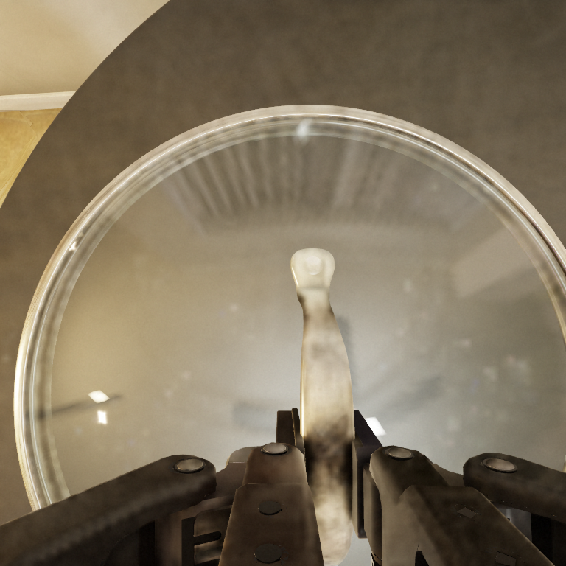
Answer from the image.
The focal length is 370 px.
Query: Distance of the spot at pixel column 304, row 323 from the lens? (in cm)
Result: 11.0 centimeters
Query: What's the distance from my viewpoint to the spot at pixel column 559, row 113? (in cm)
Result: 31.8 centimeters
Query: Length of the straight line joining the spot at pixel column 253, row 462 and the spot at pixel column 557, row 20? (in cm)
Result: 43.8 centimeters
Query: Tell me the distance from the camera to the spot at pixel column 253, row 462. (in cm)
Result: 7.4 centimeters
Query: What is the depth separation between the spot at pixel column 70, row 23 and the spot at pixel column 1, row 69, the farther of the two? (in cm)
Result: 13.4 centimeters
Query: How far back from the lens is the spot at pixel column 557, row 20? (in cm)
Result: 32.2 centimeters
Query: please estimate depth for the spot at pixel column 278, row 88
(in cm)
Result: 32.2 centimeters
